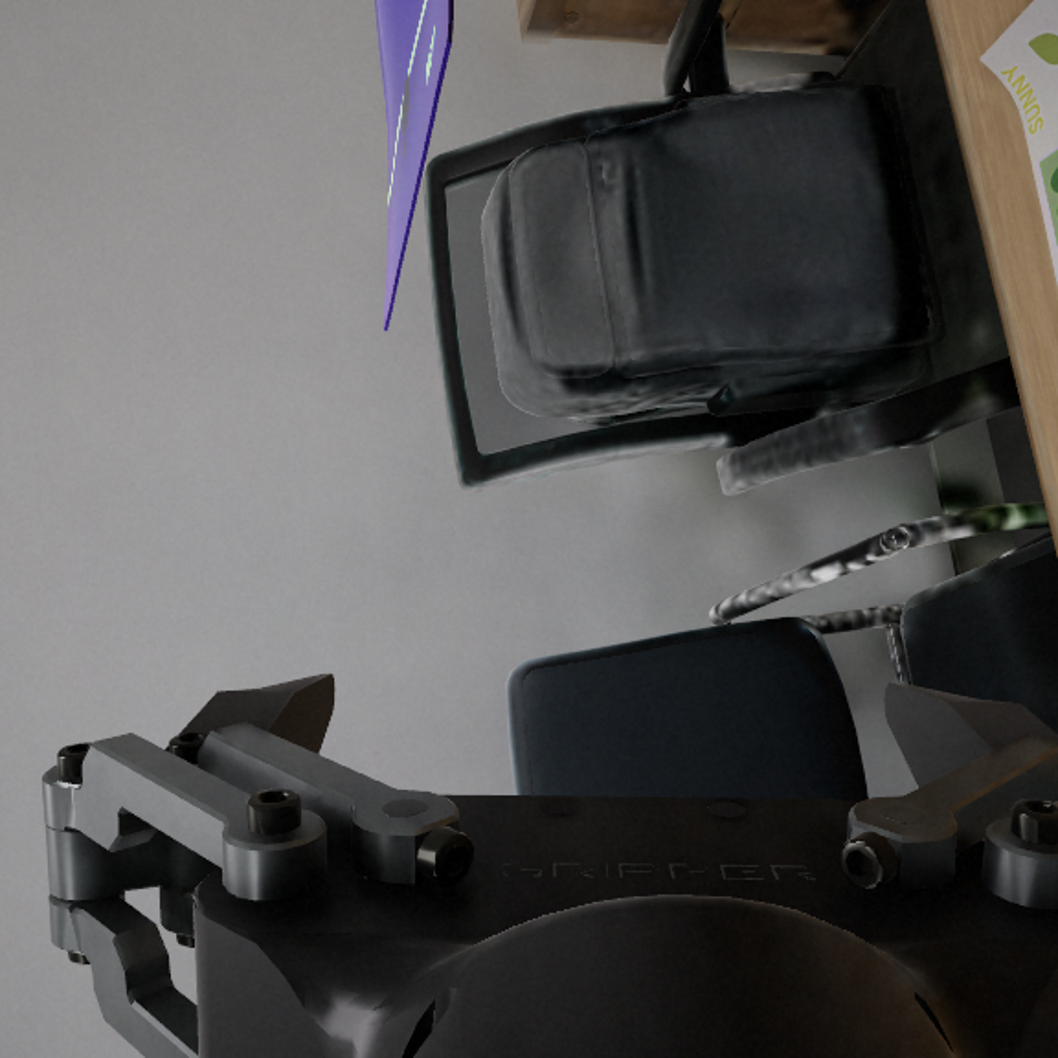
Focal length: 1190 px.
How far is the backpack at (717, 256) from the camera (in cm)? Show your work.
Real span ≈ 45.2 cm
Opposite edges: (486, 286), (916, 232)
Apparent span = √((916 - 486)² + (286 - 232)²) = 433 px
Depth = focal length · real span / apparent span = 1190 · 45.2 / 433 = 124.2 cm
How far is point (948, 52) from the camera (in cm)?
65.8
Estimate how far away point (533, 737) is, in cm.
137.8
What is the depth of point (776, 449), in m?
1.17
